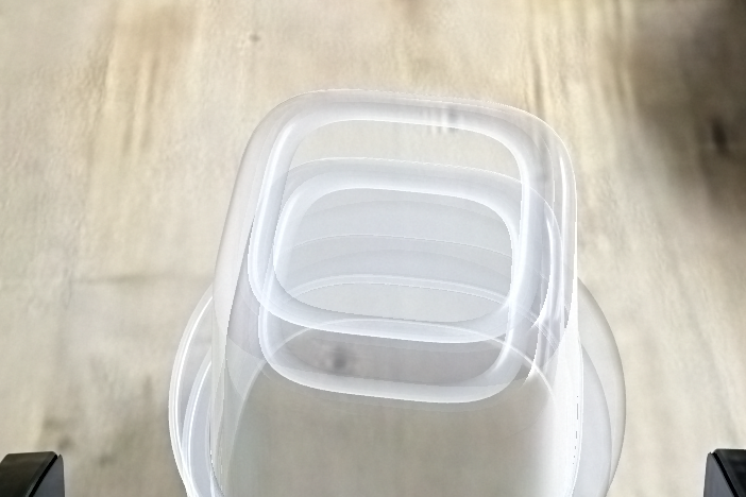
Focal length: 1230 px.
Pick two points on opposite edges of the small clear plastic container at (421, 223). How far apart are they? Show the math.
True size ≈ 7.4 cm
Opposite edges: (183, 332), (623, 372)
Size in the image = √((623 − 183)² + (372 − 332)²) = 442 px
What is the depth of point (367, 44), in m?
0.293
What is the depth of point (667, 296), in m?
0.251
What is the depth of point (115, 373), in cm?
24.0
